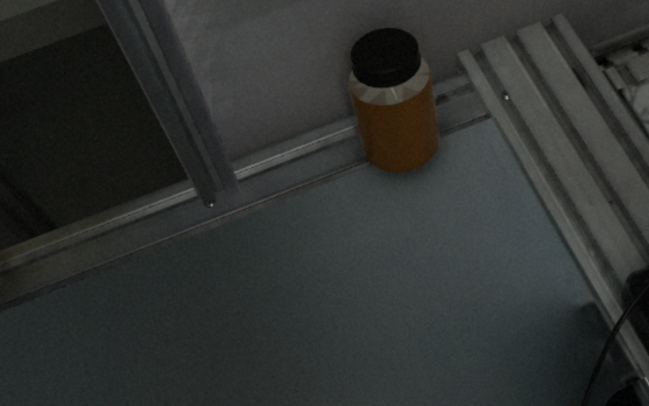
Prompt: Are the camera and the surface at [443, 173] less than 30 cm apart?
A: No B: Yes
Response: A

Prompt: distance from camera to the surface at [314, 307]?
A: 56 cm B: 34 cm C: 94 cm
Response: A

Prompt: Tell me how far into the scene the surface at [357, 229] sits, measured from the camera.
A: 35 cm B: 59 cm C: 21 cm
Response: B

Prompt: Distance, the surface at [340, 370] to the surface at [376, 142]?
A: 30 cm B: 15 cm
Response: B

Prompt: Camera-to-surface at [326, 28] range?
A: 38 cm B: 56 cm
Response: B

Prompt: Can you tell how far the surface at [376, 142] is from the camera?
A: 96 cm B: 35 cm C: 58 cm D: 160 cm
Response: C

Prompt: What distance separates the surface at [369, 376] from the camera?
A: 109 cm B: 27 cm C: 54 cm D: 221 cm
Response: C

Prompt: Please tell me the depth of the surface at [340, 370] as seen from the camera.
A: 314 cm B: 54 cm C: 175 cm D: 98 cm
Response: B

